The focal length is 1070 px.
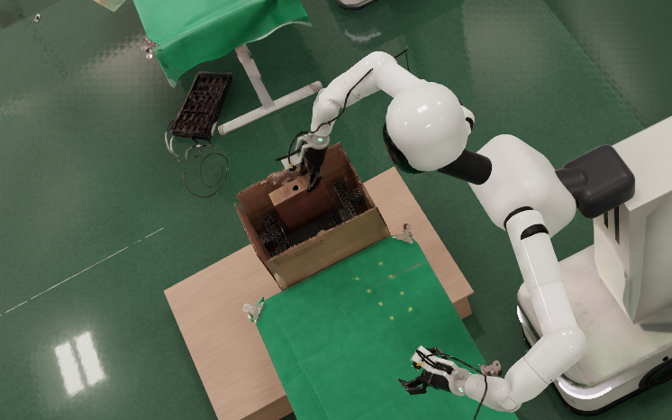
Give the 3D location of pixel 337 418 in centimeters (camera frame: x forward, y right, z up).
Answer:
(329.0, 0.4, -64.3)

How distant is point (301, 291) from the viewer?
354.9 cm

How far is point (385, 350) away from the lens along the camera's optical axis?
3.369 metres

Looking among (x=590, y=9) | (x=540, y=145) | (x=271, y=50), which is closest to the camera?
(x=540, y=145)

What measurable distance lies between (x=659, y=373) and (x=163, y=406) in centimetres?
192.1

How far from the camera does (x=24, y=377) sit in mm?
4509

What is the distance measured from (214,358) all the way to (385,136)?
174.6cm

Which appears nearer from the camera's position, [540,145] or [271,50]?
[540,145]

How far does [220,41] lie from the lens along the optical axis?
14.332 feet

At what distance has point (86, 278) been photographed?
4692 mm

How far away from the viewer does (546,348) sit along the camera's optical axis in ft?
8.605

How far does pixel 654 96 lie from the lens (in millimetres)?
4476

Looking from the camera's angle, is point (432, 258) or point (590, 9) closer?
point (432, 258)

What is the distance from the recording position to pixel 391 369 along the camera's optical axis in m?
3.330

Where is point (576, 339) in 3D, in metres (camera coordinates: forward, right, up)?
(2.607, 0.590, -0.316)

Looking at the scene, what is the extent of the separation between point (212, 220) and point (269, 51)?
936 millimetres

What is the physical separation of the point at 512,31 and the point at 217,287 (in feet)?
5.841
